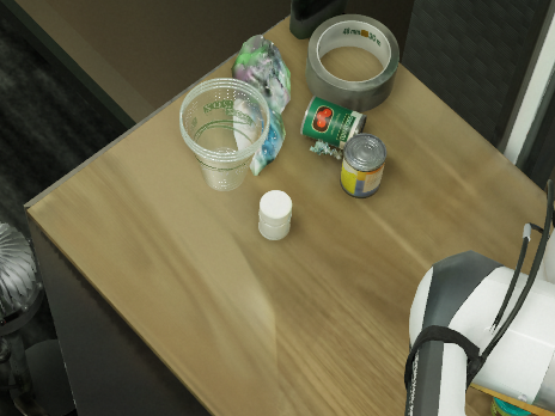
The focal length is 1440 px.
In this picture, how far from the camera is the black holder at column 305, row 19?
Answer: The distance between the lens and the black holder at column 305, row 19 is 5.5ft.
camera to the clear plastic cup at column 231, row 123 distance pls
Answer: The clear plastic cup at column 231, row 123 appears at a camera distance of 5.2ft.
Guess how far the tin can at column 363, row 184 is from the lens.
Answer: From the lens, the tin can at column 363, row 184 is about 5.2ft away.
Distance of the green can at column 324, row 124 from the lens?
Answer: The depth of the green can at column 324, row 124 is 5.3ft.
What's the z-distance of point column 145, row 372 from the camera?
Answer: The distance between the camera and point column 145, row 372 comes out to 6.8ft.
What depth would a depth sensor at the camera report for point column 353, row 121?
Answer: Point column 353, row 121 is at a depth of 5.3ft.
